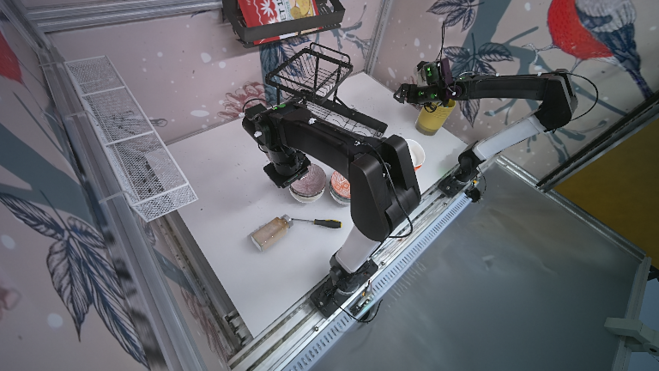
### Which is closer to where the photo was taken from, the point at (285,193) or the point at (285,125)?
The point at (285,125).

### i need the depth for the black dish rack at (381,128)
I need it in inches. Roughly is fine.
Approximately 40 inches.

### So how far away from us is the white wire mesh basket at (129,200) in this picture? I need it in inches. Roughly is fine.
Approximately 14 inches.

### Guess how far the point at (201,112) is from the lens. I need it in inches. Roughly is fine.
Approximately 37 inches.

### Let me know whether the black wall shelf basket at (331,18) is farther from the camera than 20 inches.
Yep.

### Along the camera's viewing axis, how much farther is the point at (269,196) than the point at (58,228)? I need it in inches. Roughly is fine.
Approximately 22 inches.

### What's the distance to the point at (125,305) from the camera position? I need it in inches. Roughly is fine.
Approximately 11 inches.

